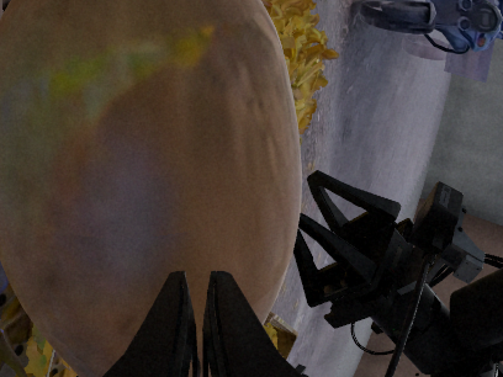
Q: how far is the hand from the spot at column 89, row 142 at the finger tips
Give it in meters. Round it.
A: roughly 0.05 meters
